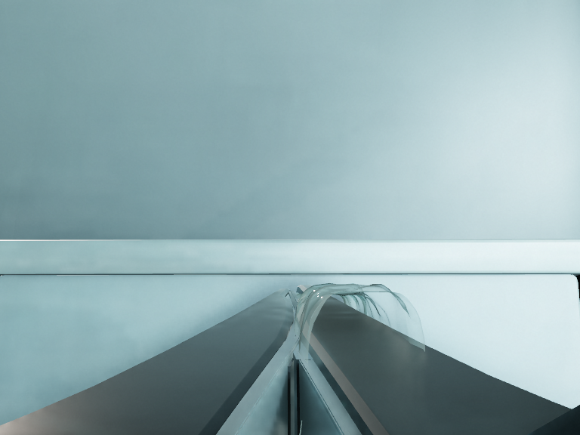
Tell me if pixel (x=288, y=134) is nearer to the camera than 5 cm.
(A) No
(B) Yes
A
Give the depth of pixel (x=187, y=234) relative to the camera.
(A) 6.2 cm
(B) 3.6 cm
(C) 10.6 cm
(D) 2.1 cm
C
What distance is pixel (x=544, y=350) from the camera at?
(A) 9.1 cm
(B) 15.4 cm
A
Less than 23 cm between the lens and pixel (x=316, y=72)?
(A) Yes
(B) No
A
Depth reading at pixel (x=188, y=51)?
(A) 11.0 cm
(B) 7.3 cm
A
Any idea how far pixel (x=544, y=350) is from pixel (x=9, y=183)?
(A) 37.6 cm
(B) 82.4 cm
(C) 17.2 cm
(D) 7.8 cm
D
